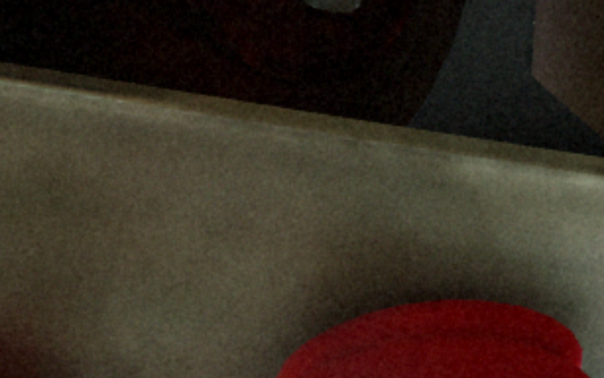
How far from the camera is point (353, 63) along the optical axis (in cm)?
73.4

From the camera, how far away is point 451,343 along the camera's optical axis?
113 millimetres

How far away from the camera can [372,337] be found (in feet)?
0.423

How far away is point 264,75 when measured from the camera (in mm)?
769

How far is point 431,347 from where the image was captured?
4.48 inches

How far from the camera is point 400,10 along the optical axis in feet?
2.266

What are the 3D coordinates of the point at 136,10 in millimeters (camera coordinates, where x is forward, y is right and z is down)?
(668, -182, -210)

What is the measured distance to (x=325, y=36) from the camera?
2.351 ft

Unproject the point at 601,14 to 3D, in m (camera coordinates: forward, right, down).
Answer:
(0.447, 0.291, -0.172)

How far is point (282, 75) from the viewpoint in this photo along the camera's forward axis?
77.0 centimetres

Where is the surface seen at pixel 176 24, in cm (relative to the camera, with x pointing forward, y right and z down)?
(72.9, -15.2, -21.5)

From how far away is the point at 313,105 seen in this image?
65.3cm
